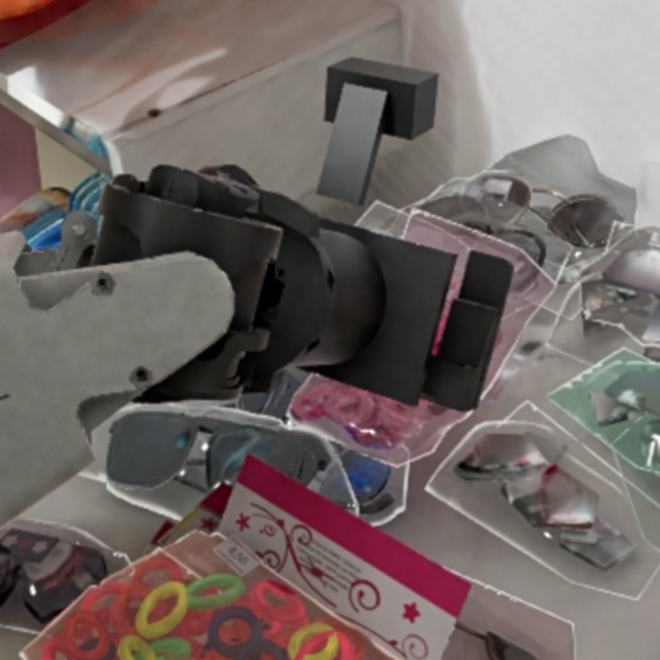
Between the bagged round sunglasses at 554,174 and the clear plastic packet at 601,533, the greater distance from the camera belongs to the bagged round sunglasses.
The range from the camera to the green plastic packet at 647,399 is 571 millimetres.
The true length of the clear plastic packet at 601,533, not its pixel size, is 111 millimetres.
